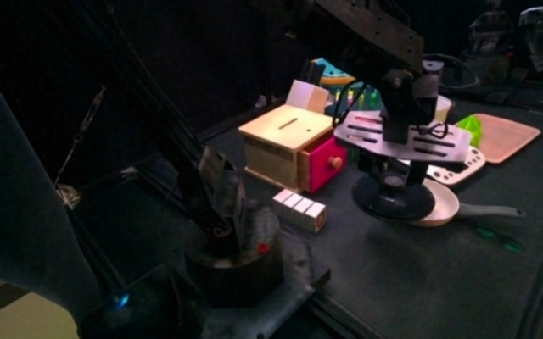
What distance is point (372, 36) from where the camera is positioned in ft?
0.851

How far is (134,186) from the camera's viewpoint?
27.88 inches

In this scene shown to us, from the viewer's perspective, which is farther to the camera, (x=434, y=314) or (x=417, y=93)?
(x=434, y=314)

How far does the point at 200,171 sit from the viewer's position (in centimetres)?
33.0

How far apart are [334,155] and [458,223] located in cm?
24.3

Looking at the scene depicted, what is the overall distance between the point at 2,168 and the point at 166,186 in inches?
13.70

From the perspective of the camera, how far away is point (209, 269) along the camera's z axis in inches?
14.27

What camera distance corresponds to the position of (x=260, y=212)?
1.404 ft

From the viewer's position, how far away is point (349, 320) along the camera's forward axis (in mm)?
414

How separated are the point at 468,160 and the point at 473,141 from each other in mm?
94

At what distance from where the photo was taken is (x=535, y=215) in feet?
1.775

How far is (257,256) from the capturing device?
36.5 cm

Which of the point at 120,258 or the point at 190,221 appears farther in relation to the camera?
the point at 120,258

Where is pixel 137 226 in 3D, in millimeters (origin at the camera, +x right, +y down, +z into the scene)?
(-249, 106, 596)

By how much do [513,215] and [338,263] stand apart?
28.2 cm

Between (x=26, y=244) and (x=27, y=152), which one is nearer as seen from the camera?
(x=26, y=244)

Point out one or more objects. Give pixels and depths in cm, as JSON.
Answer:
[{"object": "light wooden box", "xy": [299, 170], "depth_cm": 61.4}, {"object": "white block", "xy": [283, 194], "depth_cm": 58.1}]

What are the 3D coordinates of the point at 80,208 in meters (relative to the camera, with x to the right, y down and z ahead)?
(-0.390, 0.079, 0.656)
